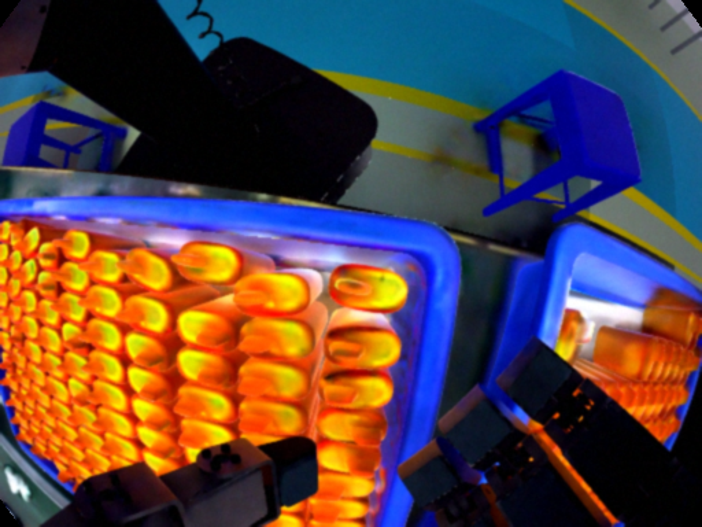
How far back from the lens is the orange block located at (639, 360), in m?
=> 0.154 meters
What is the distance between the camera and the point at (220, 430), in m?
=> 0.145 meters
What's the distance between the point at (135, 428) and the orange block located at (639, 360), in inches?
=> 16.2 inches
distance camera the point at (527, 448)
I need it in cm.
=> 8.3 centimeters
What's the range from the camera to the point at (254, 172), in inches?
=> 24.5 inches
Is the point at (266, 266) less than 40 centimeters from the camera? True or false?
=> true
